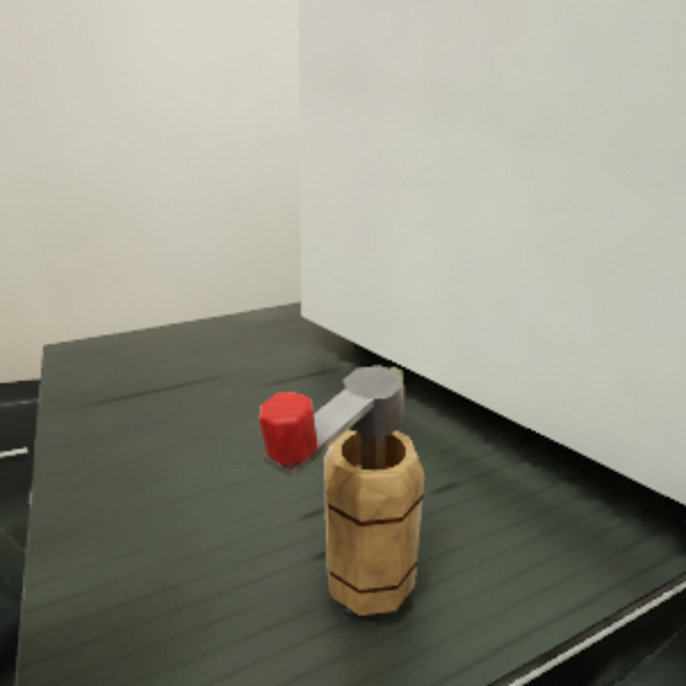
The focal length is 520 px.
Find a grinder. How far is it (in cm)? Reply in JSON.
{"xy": [381, 529], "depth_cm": 22.9}
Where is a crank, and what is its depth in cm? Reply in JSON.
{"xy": [297, 425], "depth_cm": 16.8}
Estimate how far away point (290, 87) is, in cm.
93.1
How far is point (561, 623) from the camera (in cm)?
26.6
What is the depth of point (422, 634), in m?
0.26
